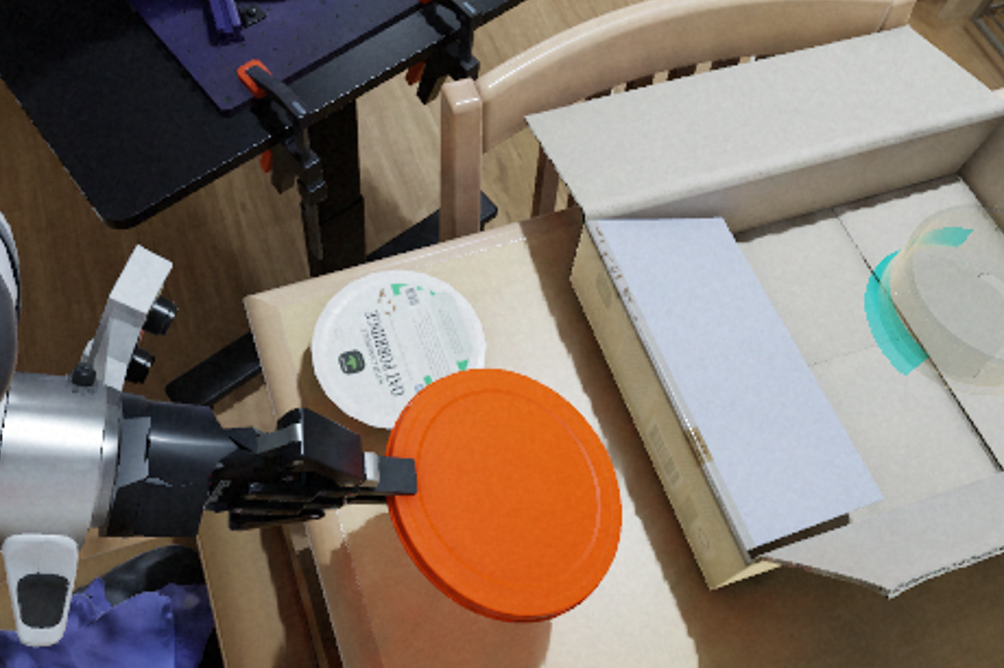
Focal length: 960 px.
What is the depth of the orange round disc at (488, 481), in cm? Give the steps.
Real size ≈ 15.7 cm
Edges: (409, 401), (595, 588)
Size in the image = √((595 - 409)² + (588 - 401)²) = 264 px
Distance = focal length · real size / size in the image = 960 · 15.7 / 264 = 57.1 cm
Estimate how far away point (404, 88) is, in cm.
194.4
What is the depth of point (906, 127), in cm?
81.2
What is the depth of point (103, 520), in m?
0.485
